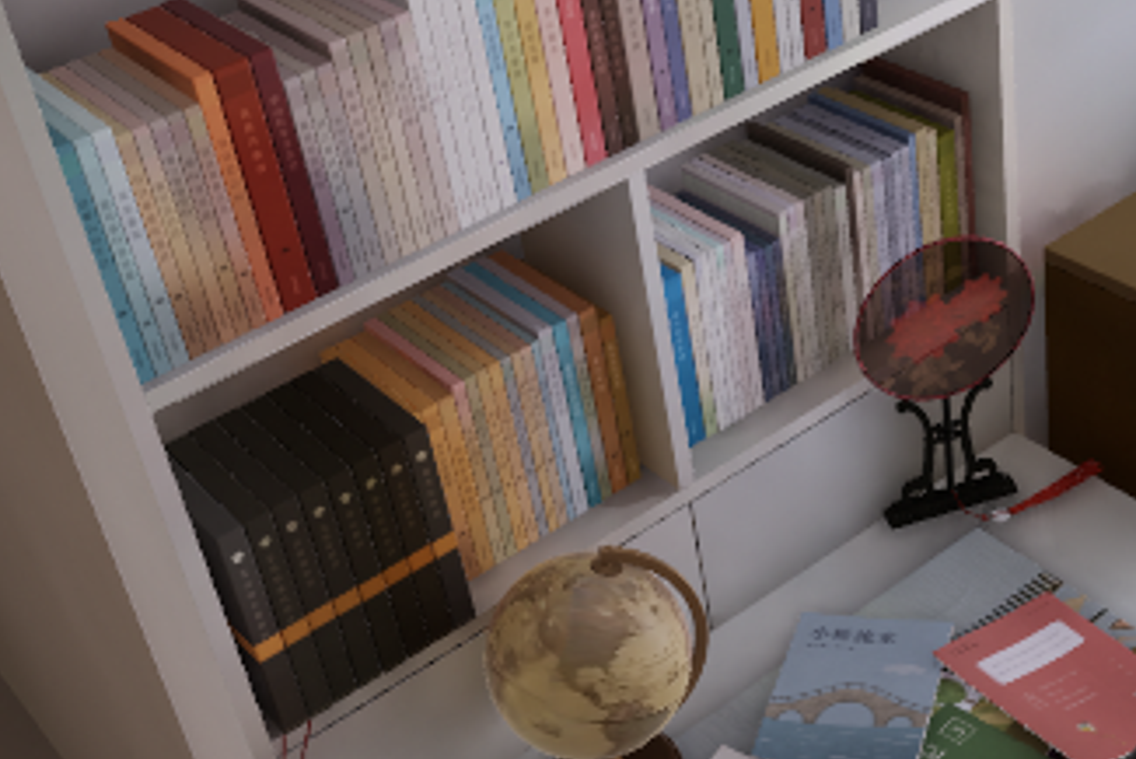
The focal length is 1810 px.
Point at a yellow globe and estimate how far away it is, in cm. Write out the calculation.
Pixel: (588, 690)
Edge pixels: (486, 667), (681, 703)
Size in the image = √((681 - 486)² + (703 - 667)²) = 198 px
Real size ≈ 18.4 cm
Distance = focal length × real size / size in the image = 1810 × 18.4 / 198 = 168.2 cm
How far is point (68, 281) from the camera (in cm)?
137.0
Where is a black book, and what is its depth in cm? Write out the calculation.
Pixel: (309, 571)
Edge pixels: (222, 427), (352, 668)
Size in the image = √((352 - 222)² + (668 - 427)²) = 274 px
Real size ≈ 25.2 cm
Distance = focal length × real size / size in the image = 1810 × 25.2 / 274 = 166.5 cm
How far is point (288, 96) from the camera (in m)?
1.428
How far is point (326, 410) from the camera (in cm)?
165.9
